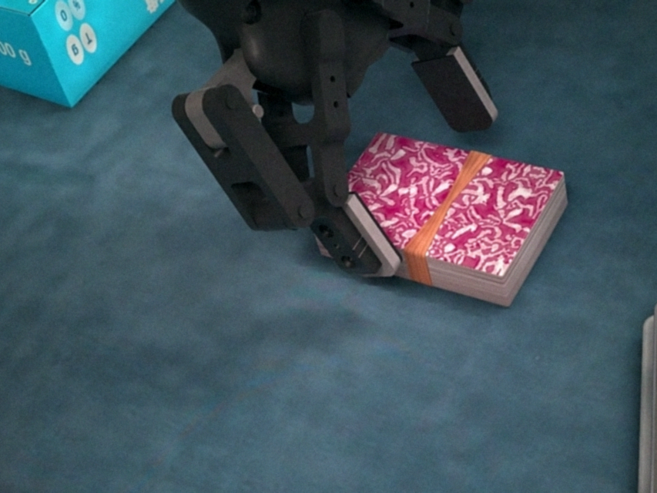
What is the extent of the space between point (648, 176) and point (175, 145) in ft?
0.727

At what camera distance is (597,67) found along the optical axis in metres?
0.577

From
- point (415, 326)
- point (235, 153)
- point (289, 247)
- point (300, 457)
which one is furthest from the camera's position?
point (289, 247)

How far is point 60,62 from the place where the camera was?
63.1 cm

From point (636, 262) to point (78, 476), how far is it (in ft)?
0.752

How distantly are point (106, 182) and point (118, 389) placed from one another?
0.417 ft

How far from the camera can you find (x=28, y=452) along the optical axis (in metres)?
0.498

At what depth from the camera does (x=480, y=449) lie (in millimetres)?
452

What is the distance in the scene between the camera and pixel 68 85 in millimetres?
640

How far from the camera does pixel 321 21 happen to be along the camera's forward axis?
1.456 ft

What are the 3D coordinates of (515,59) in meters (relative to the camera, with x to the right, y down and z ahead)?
(0.087, -0.087, 0.594)

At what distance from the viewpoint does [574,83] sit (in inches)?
22.57

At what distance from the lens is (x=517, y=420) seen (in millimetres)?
456

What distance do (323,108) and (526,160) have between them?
13.2cm

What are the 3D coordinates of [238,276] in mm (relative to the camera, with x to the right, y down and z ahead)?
(-38, 13, 538)

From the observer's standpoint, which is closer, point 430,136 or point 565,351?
point 565,351

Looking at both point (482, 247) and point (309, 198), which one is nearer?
point (309, 198)
